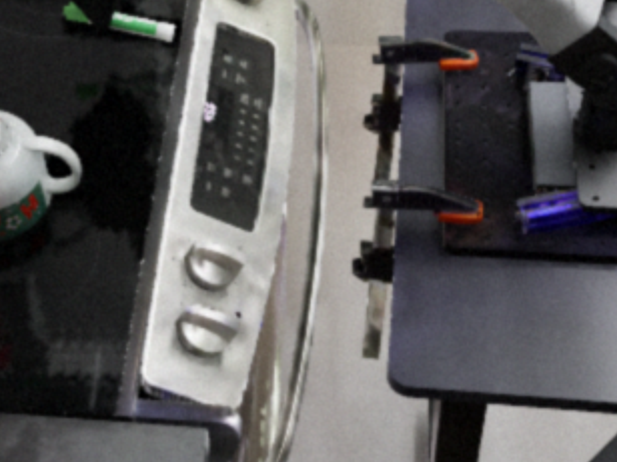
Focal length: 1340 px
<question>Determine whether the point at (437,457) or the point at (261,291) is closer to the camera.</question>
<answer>point at (261,291)</answer>
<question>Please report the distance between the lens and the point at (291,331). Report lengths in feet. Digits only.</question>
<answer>7.8</answer>
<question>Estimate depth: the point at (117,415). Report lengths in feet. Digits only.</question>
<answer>3.8</answer>
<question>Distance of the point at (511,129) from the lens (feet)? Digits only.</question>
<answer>4.5</answer>
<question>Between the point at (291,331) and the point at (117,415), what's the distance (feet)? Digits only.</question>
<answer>4.0</answer>
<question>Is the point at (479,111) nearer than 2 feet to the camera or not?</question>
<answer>Nope.</answer>
